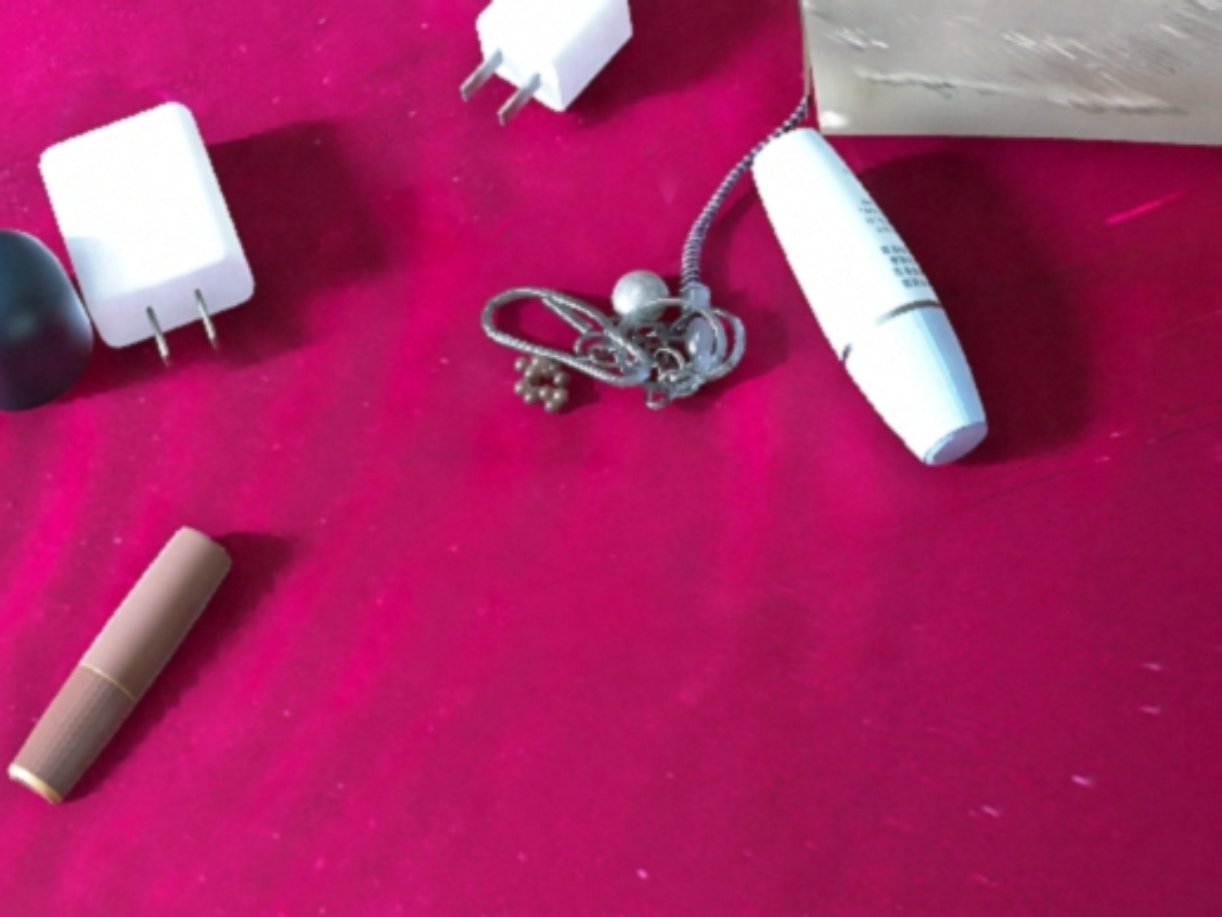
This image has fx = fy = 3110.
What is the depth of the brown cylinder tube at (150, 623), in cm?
74.9
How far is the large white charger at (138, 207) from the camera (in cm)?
79.2
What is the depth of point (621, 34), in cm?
80.1
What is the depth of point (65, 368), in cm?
77.6
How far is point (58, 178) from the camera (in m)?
0.78
